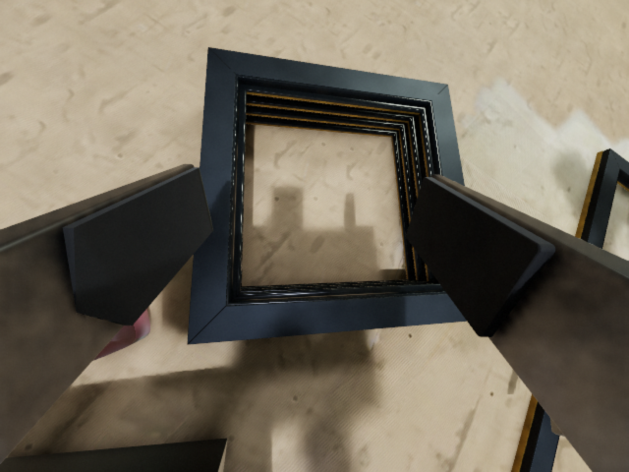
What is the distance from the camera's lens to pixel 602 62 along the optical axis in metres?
0.339

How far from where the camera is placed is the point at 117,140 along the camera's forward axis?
7.25 inches

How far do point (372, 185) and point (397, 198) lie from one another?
3.0 centimetres

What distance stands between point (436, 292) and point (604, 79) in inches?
19.43

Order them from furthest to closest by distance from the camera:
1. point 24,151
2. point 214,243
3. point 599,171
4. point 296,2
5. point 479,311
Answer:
1. point 599,171
2. point 296,2
3. point 24,151
4. point 214,243
5. point 479,311

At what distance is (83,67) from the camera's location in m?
0.190

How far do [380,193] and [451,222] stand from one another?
163 millimetres

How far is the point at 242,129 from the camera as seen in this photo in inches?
6.26

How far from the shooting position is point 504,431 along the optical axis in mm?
200

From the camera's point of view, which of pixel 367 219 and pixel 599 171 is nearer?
pixel 367 219

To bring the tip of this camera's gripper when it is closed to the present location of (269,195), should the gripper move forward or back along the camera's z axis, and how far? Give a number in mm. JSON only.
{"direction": "forward", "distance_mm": 109}

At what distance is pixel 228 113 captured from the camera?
153 mm

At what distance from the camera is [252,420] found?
0.542ft

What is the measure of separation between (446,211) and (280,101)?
0.173 metres

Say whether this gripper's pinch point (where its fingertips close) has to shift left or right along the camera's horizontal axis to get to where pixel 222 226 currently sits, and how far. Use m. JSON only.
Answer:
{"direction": "left", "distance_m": 0.059}

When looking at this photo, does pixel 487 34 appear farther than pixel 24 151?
Yes

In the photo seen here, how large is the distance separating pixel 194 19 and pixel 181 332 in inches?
11.99

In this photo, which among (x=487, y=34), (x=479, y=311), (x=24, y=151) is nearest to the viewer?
(x=479, y=311)

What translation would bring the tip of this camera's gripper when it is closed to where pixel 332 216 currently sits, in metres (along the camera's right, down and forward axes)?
(0.019, -0.005, 0.116)

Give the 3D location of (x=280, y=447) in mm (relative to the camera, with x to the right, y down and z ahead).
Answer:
(-26, 165, 165)

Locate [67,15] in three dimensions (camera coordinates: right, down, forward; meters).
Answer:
(-0.228, -0.203, 0.196)

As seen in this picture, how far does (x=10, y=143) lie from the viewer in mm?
169

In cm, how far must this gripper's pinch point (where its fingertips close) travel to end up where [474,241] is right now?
5.8

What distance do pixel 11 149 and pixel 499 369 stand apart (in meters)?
0.471

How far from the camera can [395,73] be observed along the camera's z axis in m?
0.256

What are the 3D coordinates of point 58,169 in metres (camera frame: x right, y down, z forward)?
(-0.207, -0.054, 0.172)

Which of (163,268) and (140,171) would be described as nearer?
(163,268)
